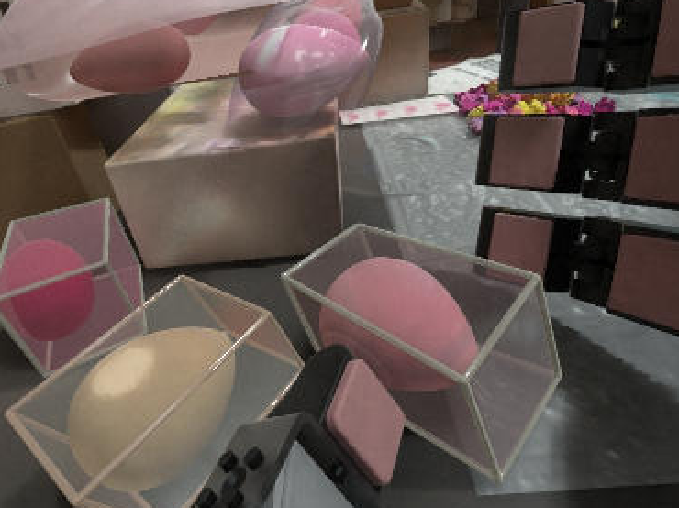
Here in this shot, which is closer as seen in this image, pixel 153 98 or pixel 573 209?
pixel 573 209

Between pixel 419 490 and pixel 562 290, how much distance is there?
3.23 inches

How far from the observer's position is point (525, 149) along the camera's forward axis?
0.158 metres

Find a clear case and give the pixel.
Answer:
(422,343)

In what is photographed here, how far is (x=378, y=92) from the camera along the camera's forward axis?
384 millimetres

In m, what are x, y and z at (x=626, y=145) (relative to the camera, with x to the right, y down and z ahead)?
(0.088, -0.034, 0.147)

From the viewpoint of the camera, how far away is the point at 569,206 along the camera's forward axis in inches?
9.66

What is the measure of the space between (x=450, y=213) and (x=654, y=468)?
140 mm

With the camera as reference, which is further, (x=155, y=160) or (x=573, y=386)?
(x=155, y=160)

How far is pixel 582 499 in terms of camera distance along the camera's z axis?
0.447ft

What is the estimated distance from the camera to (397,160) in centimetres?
30.9

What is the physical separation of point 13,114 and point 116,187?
0.266ft

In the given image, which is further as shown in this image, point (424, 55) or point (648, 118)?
point (424, 55)

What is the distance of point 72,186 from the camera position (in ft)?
0.805

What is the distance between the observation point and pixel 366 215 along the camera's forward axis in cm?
26.0

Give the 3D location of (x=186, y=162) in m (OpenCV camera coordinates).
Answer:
(-0.071, -0.043, 0.199)

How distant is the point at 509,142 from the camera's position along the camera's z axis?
0.161 meters

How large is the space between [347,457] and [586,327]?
0.399 feet

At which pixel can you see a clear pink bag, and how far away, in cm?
[131,21], 16.2 cm
